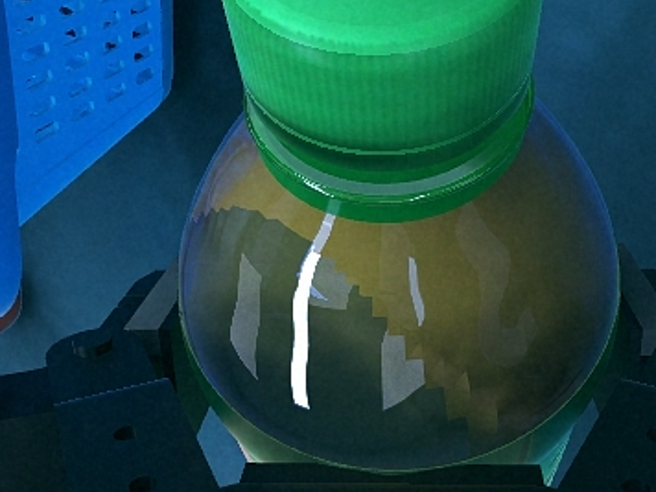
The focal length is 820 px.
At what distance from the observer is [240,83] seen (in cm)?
28.1

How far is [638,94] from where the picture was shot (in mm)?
202

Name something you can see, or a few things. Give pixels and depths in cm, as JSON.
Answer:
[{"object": "green tea bottle", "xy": [511, 378], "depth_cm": 9.6}]

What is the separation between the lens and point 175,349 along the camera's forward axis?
12.0 cm

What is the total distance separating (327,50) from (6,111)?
0.145 metres

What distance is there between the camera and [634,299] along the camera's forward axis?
0.388 feet

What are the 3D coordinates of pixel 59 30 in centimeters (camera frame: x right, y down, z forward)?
(-7.3, -5.9, 22.9)

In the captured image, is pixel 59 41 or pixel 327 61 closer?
pixel 327 61

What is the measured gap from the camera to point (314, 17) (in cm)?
6.8

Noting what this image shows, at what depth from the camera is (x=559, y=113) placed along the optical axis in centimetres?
21.7

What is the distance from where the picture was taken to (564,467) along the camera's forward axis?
0.870ft

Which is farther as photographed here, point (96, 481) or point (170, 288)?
point (170, 288)

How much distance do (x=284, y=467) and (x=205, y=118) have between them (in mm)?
225

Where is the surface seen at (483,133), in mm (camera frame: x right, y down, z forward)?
(15, -11, 78)

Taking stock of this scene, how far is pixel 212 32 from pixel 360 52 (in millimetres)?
223

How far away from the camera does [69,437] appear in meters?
0.082
